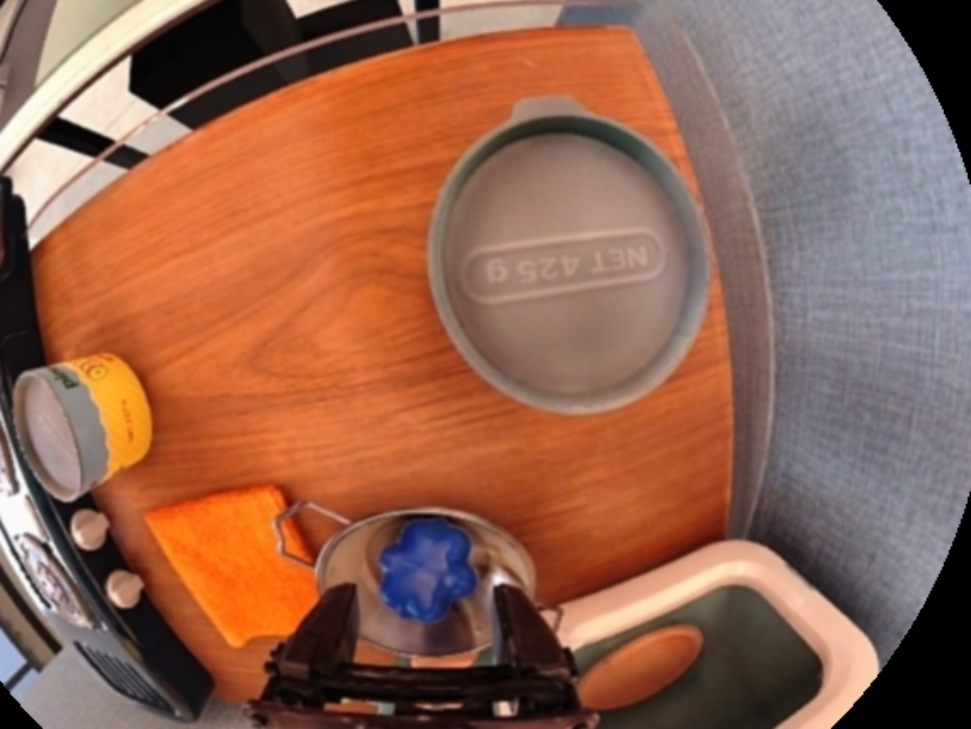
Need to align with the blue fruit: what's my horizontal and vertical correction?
0.005 meters to the right and 0.018 meters up
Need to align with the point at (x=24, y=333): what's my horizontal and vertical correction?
0.254 meters to the left and 0.110 meters up
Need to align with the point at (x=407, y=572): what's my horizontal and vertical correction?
0.007 meters to the left and 0.010 meters up
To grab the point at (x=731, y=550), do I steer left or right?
right
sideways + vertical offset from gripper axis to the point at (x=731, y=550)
0.176 meters to the right and 0.016 meters down
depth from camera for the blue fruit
0.138 meters
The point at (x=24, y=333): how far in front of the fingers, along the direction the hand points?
0.014 meters
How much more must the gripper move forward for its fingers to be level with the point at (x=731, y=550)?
0.023 meters
